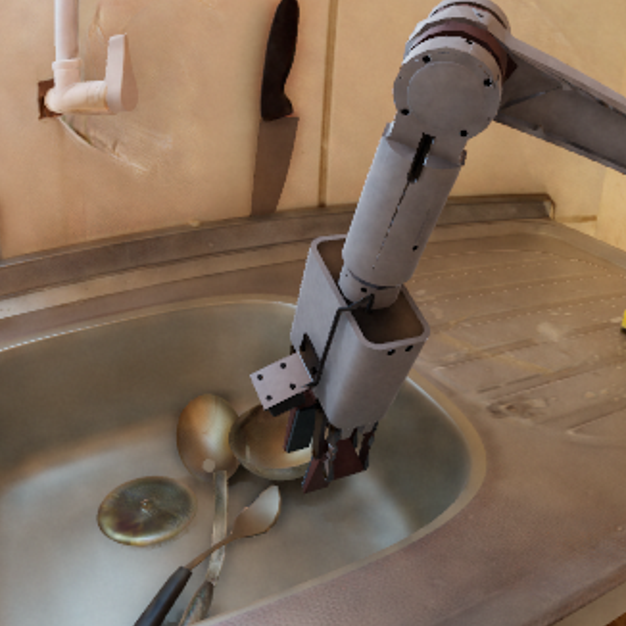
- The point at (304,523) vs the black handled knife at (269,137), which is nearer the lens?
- The point at (304,523).
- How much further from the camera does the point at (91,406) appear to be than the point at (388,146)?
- 28.3 cm.
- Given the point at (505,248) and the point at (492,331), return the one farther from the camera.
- The point at (505,248).
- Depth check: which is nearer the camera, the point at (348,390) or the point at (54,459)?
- The point at (348,390).
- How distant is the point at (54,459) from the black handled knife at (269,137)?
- 37.3 cm.
